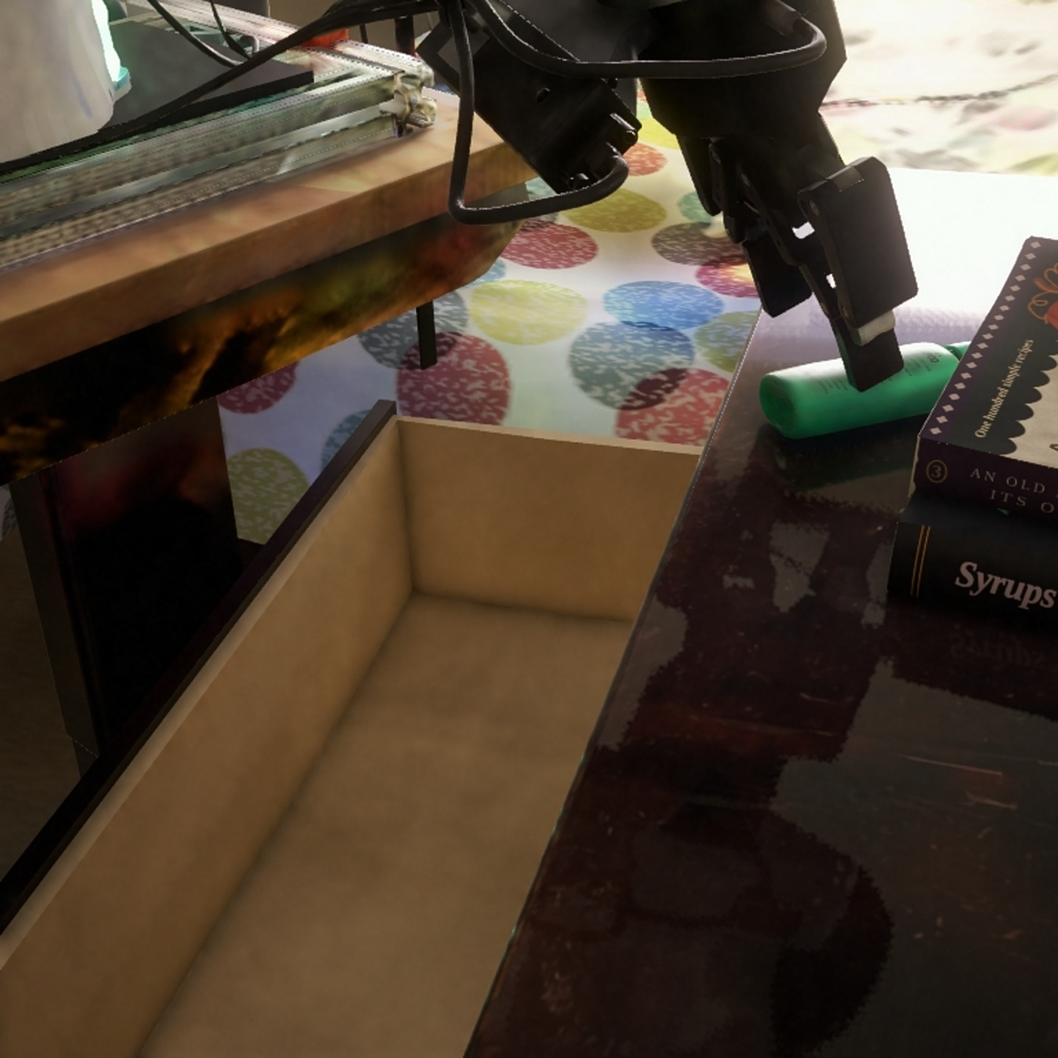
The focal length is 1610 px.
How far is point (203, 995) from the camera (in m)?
0.793
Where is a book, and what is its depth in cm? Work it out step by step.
Location: (981, 579)
Edges: (969, 608), (993, 507)
Apparent span = √((993 − 969)² + (608 − 507)²) = 104 px
Actual span ≈ 3.6 cm
Distance from the camera = focal length × actual span / apparent span = 1610 × 3.6 / 104 = 55.7 cm
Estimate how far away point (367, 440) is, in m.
0.994
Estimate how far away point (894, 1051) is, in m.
0.394
